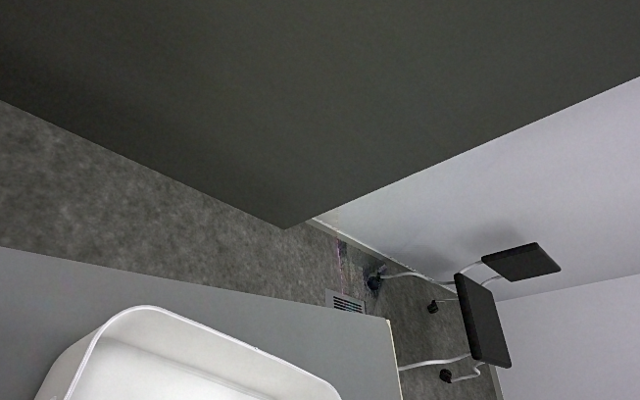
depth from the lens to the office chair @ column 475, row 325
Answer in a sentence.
Along the camera's viewing axis, the office chair @ column 475, row 325 is 189.4 centimetres out.
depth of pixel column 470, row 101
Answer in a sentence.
Along the camera's viewing axis, pixel column 470, row 101 is 110.7 centimetres out.
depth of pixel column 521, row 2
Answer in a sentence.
Along the camera's viewing axis, pixel column 521, row 2 is 84.8 centimetres out.
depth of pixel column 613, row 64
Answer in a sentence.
Along the camera's viewing axis, pixel column 613, row 64 is 100.9 centimetres out.
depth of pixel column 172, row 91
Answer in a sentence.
Along the camera's viewing axis, pixel column 172, row 91 is 103.2 centimetres out.
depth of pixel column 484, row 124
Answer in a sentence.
Along the camera's viewing axis, pixel column 484, row 124 is 119.4 centimetres out.
